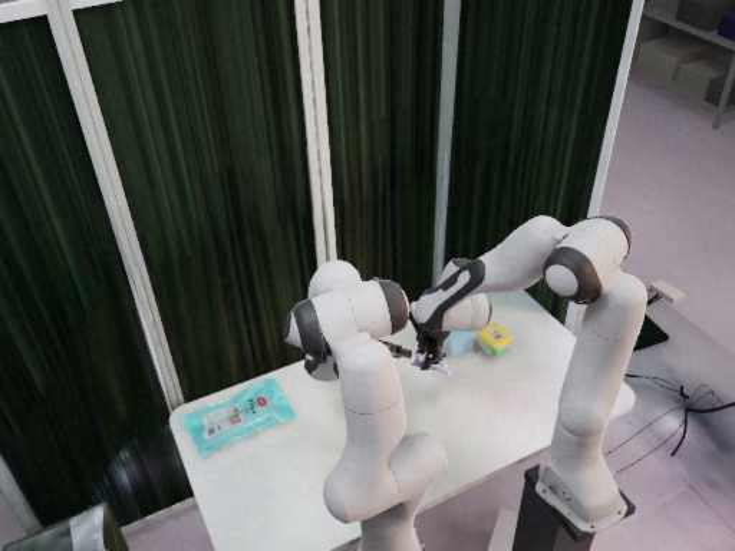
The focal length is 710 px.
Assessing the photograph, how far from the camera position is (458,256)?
248.7 centimetres

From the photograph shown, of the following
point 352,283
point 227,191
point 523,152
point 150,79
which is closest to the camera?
point 352,283

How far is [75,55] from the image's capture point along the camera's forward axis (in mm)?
1478

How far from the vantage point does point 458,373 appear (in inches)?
80.63

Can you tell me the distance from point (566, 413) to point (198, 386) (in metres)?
1.190

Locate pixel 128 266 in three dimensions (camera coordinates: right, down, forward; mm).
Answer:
(-613, -24, 1818)

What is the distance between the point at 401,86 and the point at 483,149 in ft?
1.166

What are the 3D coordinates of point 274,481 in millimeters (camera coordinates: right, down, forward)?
(-233, 518, 1785)

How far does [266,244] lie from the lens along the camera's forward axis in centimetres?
201.1

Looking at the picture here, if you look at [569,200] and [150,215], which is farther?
[569,200]

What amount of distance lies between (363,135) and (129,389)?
3.284 feet

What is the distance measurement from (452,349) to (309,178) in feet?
2.124

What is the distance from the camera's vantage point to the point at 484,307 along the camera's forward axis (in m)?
1.660

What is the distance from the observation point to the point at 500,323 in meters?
2.205

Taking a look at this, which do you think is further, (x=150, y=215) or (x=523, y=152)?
(x=523, y=152)

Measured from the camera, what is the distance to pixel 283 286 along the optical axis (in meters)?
2.127

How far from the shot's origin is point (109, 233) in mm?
1758
